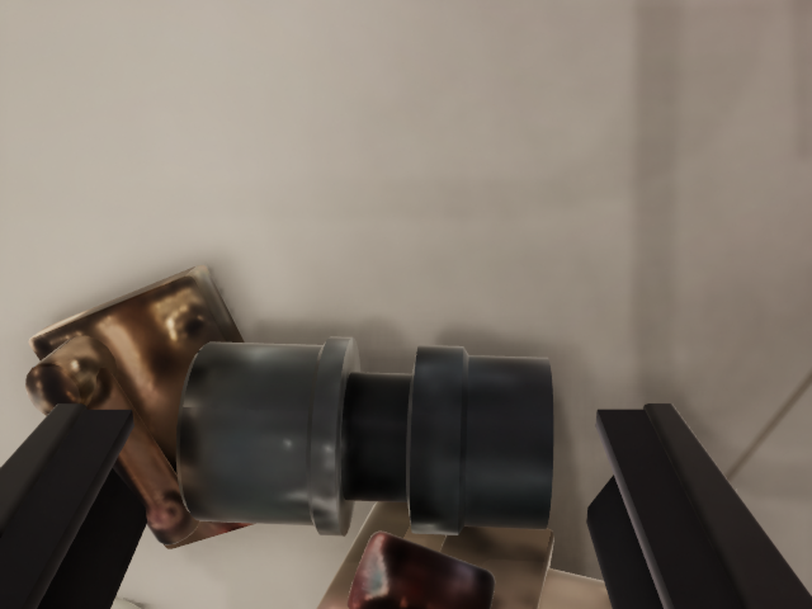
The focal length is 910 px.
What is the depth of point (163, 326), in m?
0.172
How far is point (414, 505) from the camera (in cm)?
14.3
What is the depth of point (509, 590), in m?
0.156
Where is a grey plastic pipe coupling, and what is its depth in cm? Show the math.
Pixel: (251, 418)
Edge pixels: (176, 436), (552, 436)
Size in the image = 552 - 176 = 376 px
Real size ≈ 5.9 cm
Depth = focal length · real size / size in the image = 910 · 5.9 / 376 = 14.3 cm
